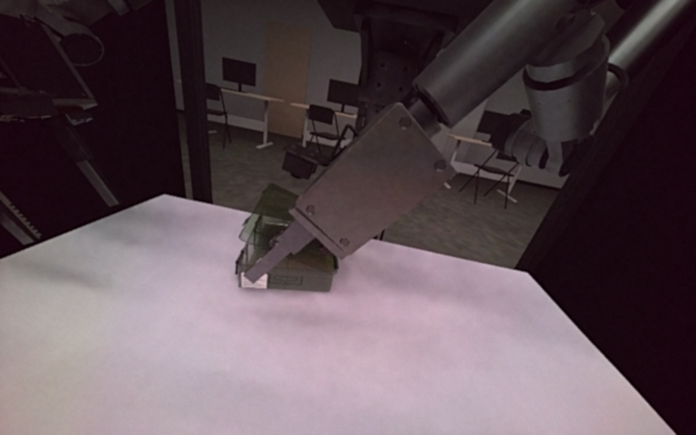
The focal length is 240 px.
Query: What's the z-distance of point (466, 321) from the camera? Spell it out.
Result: three hundred forty-five millimetres
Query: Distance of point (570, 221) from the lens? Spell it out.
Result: one thousand three hundred one millimetres
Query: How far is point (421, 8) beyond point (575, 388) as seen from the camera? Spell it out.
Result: fifty-eight millimetres
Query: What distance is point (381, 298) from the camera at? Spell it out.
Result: three hundred fifty-five millimetres
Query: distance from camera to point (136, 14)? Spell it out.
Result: one thousand seventy-seven millimetres
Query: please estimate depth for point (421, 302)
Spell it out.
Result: three hundred sixty-four millimetres
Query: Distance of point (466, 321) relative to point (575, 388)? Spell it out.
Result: one hundred twenty-six millimetres
